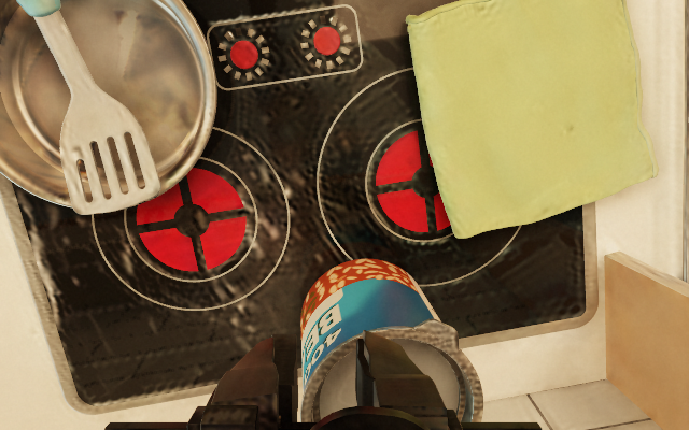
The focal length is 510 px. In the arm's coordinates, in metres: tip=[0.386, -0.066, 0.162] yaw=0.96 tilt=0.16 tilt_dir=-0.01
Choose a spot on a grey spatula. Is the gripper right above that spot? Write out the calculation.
Grey spatula: at (88, 102)
Going straight down, the gripper lands at: (316, 272)
Offset right in the image ~ -0.090 m
Offset up in the image ~ 0.083 m
Image right, in the arm's axes = (cos(yaw), sin(yaw)) = (cos(0.96), sin(0.96)) = (0.574, 0.819)
Image up, in the arm's axes = (-sin(yaw), cos(yaw)) = (-0.819, 0.574)
Move = offset right * image right + offset up * image up = -0.090 * (0.574, 0.819) + 0.083 * (-0.819, 0.574) = (-0.120, -0.026) m
New position = tip + move = (0.386, -0.066) + (-0.120, -0.026) = (0.266, -0.092) m
Length of the move = sqrt((-0.120)**2 + (-0.026)**2) = 0.123 m
Lined up (within 0.02 m)? 0.123 >= 0.02, so no
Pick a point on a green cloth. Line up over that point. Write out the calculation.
Green cloth: at (538, 129)
Going straight down, the gripper lands at: (316, 272)
Offset right in the image ~ 0.104 m
Offset up in the image ~ 0.070 m
Image right, in the arm's axes = (cos(yaw), sin(yaw)) = (cos(0.96), sin(0.96)) = (0.574, 0.819)
Image up, in the arm's axes = (-sin(yaw), cos(yaw)) = (-0.819, 0.574)
Move = offset right * image right + offset up * image up = 0.104 * (0.574, 0.819) + 0.070 * (-0.819, 0.574) = (0.002, 0.125) m
New position = tip + move = (0.386, -0.066) + (0.002, 0.125) = (0.388, 0.059) m
Length of the move = sqrt(0.002**2 + 0.125**2) = 0.125 m
Lined up before the move (within 0.02 m)? 0.125 >= 0.02, so no
